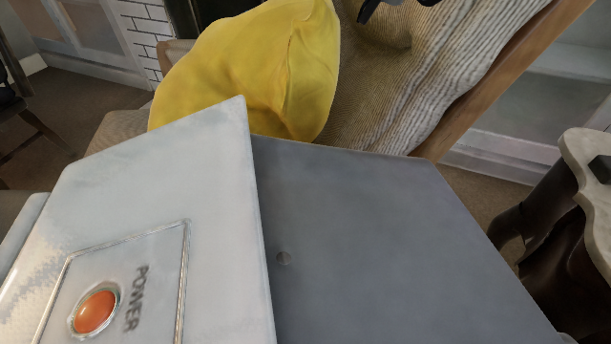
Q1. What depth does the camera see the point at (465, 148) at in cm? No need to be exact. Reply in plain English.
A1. About 121 cm from the camera.

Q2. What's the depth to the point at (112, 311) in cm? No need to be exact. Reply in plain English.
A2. It's about 9 cm away.

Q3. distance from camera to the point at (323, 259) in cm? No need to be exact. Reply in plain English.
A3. Roughly 12 cm from the viewpoint.

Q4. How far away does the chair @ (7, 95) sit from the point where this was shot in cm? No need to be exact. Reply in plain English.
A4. Depth: 105 cm.

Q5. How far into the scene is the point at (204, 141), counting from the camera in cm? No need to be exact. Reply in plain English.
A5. Its depth is about 14 cm.

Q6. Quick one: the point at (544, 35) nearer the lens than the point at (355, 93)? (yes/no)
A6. yes

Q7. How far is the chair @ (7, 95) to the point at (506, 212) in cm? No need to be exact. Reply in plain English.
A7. Estimated: 166 cm.

